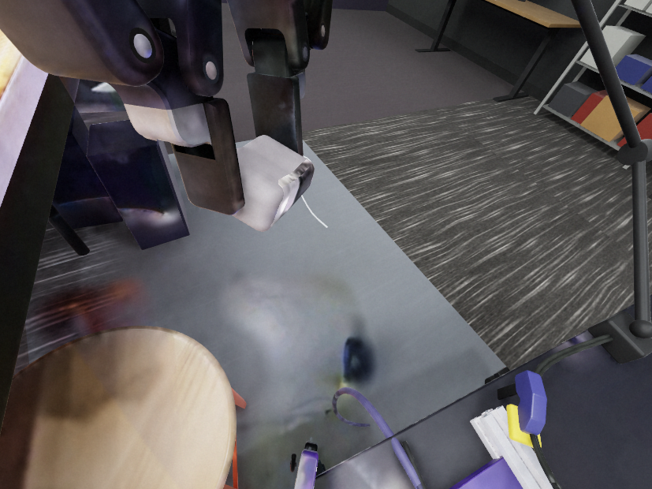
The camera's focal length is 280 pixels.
Given the spot at pixel 380,433 and the grey rounded block at 274,169, the farther one from the lens is the spot at pixel 380,433.
In camera coordinates, the spot at pixel 558,292 has a depth of 152.8 centimeters.
Comparing how far the spot at pixel 448,251 and the spot at pixel 1,449 are from the camera, the farther is the spot at pixel 448,251.
In this image, the depth of the spot at pixel 419,292 is roughly 138.1 centimeters.
Looking at the spot at pixel 319,29 and the spot at pixel 214,468, the one further back is the spot at pixel 214,468.
